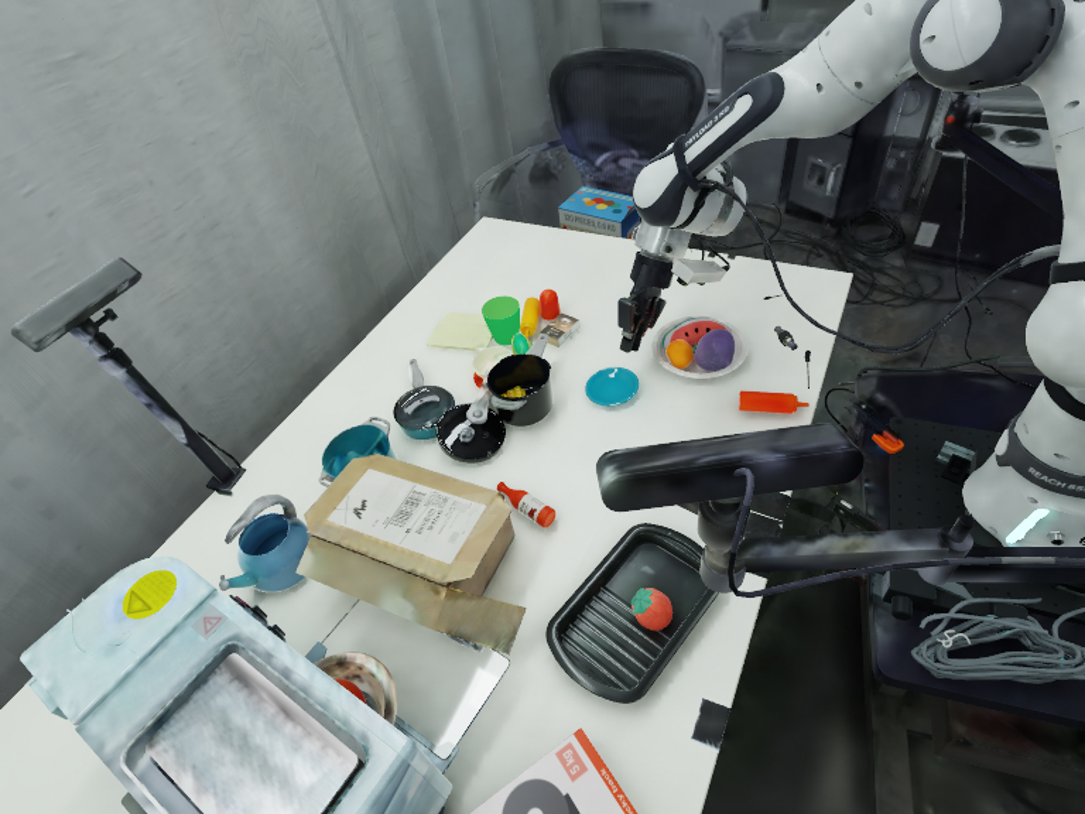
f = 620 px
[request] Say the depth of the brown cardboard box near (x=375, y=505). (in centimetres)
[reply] Approximately 89.5cm
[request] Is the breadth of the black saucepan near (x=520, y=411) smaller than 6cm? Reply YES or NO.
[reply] NO
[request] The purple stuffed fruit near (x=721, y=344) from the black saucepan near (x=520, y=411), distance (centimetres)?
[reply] Approximately 38.1cm
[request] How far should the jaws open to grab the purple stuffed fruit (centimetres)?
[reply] Approximately 7.4cm
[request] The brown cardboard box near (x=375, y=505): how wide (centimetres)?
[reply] Approximately 28.5cm
